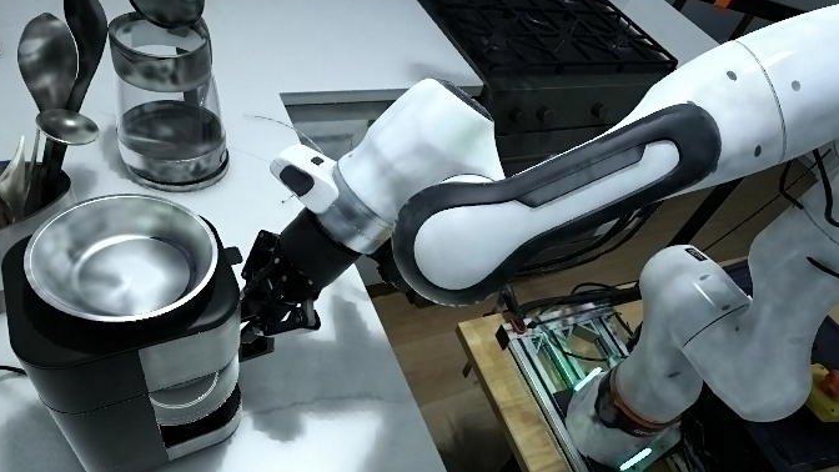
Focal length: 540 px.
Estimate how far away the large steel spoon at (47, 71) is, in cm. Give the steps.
Actual span ≈ 10.5 cm
Endpoints: (47, 12), (47, 109)
Span in the image = 109 - 12 = 97 px
Distance = focal length · actual span / span in the image = 540 · 10.5 / 97 = 58.5 cm
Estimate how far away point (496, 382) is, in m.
1.018
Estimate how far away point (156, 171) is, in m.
0.818
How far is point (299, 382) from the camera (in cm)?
70.9
